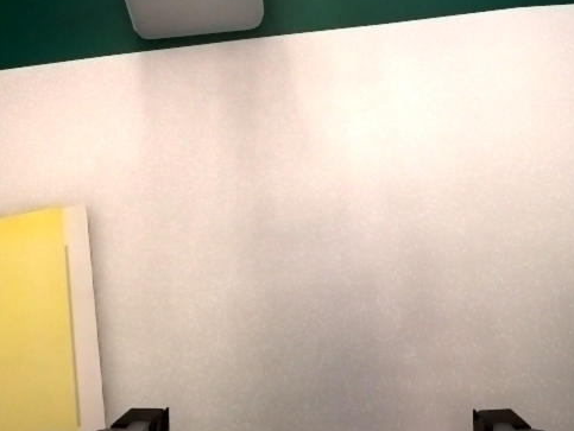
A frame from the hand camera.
What's the camera depth reading for the spot at pixel x=271, y=378? (Unit: mm)

The spot at pixel x=271, y=378 appears at a camera distance of 227 mm.

please estimate depth for the spot at pixel x=12, y=340
(Unit: mm)

Measured from the camera, the spot at pixel x=12, y=340 is 233 mm away.

For this image, determine the depth of the spot at pixel x=478, y=365. (Unit: mm)

Looking through the camera, the spot at pixel x=478, y=365 is about 225 mm away.

please estimate depth for the spot at pixel x=24, y=122
(Unit: mm)

Measured from the camera, the spot at pixel x=24, y=122 is 277 mm away.

How far does the spot at pixel x=540, y=425 lie from the point of view of this shot? (Unit: mm)

The spot at pixel x=540, y=425 is at a depth of 216 mm.

From this vantage point, how far off is the spot at pixel x=497, y=159? (Unit: mm)

The camera's distance to the spot at pixel x=497, y=159 comes out to 258 mm.

Calculate the distance from the spot at pixel x=24, y=122 to the spot at pixel x=478, y=365. (Unit: mm)

Straight-line distance, the spot at pixel x=24, y=122 to the spot at pixel x=478, y=365: 174 mm.

How far into the scene is the spot at pixel x=221, y=54, counting from the camera? (Unit: mm)

Measured from the camera, the spot at pixel x=221, y=54 is 287 mm away.

